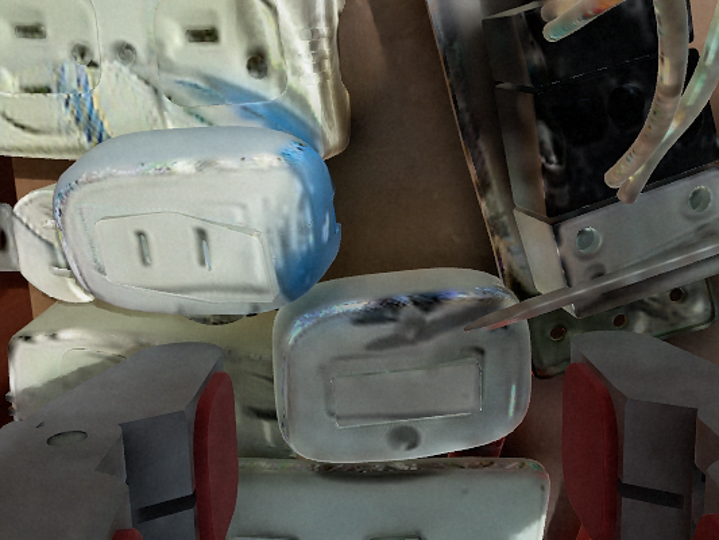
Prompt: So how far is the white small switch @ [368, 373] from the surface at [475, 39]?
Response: about 7.7 cm

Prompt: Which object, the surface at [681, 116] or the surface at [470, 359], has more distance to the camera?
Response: the surface at [470, 359]

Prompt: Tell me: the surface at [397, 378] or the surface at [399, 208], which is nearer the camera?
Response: the surface at [397, 378]

